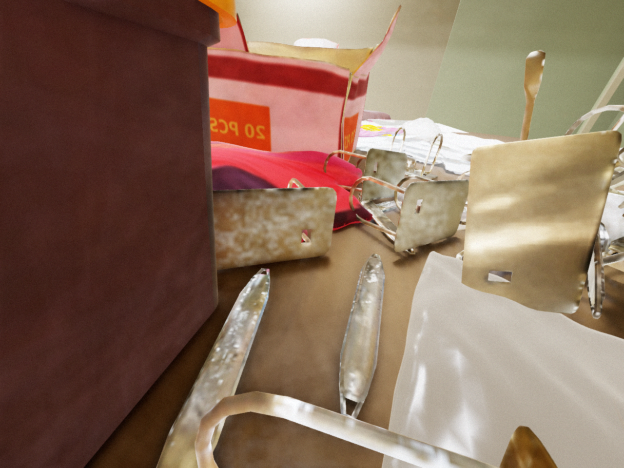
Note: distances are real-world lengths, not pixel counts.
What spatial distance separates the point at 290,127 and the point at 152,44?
37.5cm

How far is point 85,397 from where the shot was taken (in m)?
0.065

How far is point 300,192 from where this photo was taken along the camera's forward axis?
15.0 cm

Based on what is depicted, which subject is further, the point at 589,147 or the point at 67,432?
the point at 589,147

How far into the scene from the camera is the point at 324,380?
10.2 cm

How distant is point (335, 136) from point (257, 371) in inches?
14.67

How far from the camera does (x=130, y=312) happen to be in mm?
72

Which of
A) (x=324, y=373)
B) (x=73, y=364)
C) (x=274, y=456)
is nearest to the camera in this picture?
(x=73, y=364)

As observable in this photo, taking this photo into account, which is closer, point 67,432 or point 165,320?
point 67,432

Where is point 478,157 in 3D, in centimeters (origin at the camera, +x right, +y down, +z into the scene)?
(8.8, -4.1, 12.3)

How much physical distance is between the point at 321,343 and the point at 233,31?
441mm

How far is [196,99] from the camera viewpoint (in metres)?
0.074

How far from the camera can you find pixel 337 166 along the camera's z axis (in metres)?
0.330

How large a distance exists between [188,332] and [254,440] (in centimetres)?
5.2

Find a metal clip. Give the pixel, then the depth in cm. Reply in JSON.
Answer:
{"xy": [550, 242], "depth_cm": 12.2}

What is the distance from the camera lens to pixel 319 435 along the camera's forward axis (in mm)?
86

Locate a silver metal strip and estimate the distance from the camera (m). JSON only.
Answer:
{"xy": [354, 357], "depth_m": 0.109}

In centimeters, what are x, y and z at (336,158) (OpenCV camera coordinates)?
(3.8, -11.8, 36.0)

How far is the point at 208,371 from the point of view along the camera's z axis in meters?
0.098
